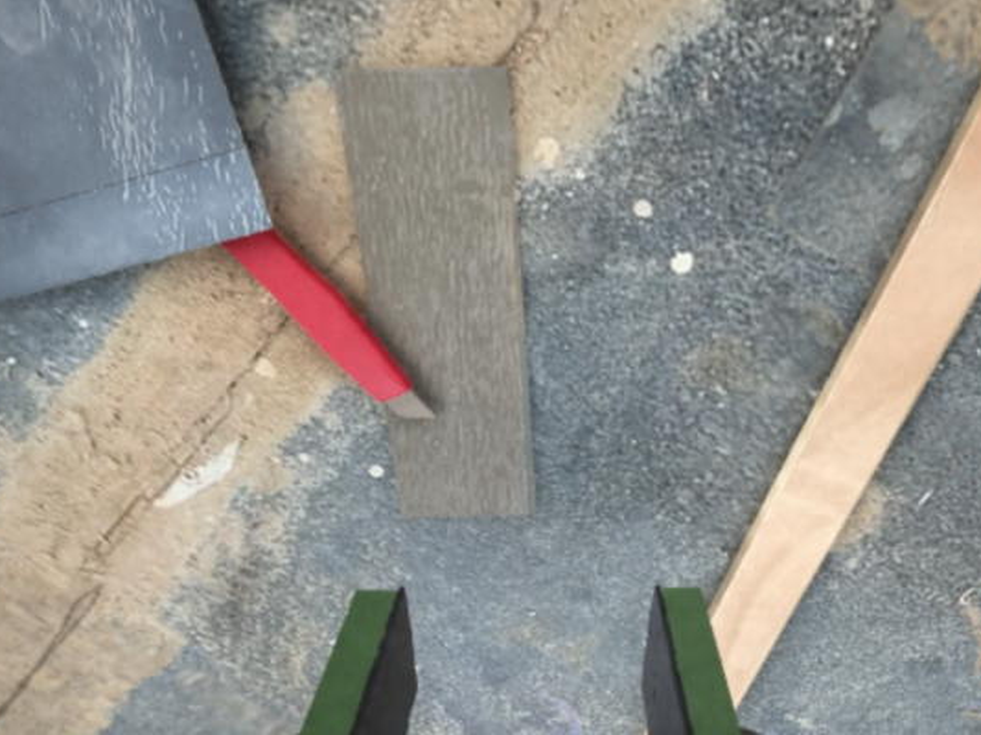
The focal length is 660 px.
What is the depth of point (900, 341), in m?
0.279
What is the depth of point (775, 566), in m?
0.323
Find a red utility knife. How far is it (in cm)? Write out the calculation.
Pixel: (282, 258)
Edges: (315, 342), (353, 305)
Apparent span = √((353 - 315)² + (342 - 305)²) = 53 px
Actual span ≈ 2.3 cm
Distance = focal length · actual span / apparent span = 660 · 2.3 / 53 = 28.6 cm
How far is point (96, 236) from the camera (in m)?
0.247
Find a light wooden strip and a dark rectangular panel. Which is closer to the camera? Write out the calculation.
Light wooden strip: at (821, 465), depth ≈ 30.1 cm
Dark rectangular panel: at (196, 192), depth ≈ 24.2 cm
Compare the depths: 24.2 < 30.1
Closer to the camera: dark rectangular panel
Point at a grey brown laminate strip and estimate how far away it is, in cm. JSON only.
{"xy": [455, 161], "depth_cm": 25.8}
